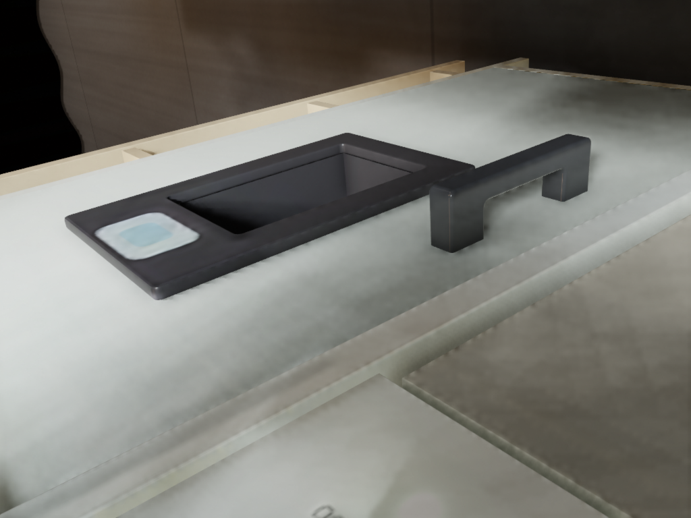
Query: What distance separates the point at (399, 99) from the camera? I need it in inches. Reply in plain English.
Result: Approximately 20.9 inches.
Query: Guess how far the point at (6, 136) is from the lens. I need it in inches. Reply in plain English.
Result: I'd say 68.4 inches.
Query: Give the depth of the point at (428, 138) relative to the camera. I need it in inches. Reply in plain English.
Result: It's about 16.9 inches away.
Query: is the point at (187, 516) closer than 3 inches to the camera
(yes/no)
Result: No
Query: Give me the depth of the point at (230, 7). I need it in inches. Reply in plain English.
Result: It's roughly 40.4 inches from the lens.
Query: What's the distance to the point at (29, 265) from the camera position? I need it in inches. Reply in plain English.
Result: It's about 12.0 inches away.
